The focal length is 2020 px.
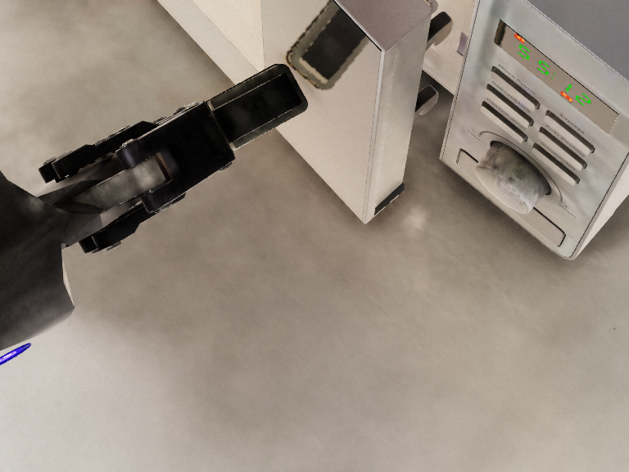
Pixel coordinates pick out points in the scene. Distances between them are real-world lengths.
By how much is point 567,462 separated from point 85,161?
27.5 centimetres

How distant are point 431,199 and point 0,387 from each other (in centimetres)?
21.6

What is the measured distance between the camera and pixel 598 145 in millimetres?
764

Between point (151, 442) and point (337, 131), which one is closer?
point (337, 131)

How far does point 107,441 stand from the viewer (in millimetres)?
912

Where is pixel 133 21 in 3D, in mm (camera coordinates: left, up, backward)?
(86, 102, -961)

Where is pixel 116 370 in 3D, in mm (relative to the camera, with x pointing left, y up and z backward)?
(90, -61, -920)

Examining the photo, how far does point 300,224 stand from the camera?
3.074 feet

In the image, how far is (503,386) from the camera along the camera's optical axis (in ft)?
3.016

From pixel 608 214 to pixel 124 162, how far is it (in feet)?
0.792

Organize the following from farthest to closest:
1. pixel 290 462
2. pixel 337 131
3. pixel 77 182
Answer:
1. pixel 290 462
2. pixel 337 131
3. pixel 77 182

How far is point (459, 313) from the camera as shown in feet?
3.042

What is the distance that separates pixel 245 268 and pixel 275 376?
0.172 feet

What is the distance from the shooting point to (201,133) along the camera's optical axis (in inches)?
30.77

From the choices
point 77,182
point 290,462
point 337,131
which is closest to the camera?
point 77,182

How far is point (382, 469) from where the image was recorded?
0.910 metres

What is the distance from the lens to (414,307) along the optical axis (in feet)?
3.044

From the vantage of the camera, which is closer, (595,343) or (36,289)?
(36,289)

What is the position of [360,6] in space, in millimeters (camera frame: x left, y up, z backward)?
(-16, 79, -697)

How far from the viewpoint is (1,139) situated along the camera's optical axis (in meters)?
0.946

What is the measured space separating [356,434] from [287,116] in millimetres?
170

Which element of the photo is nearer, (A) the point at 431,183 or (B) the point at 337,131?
(B) the point at 337,131

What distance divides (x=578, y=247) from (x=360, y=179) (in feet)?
0.339
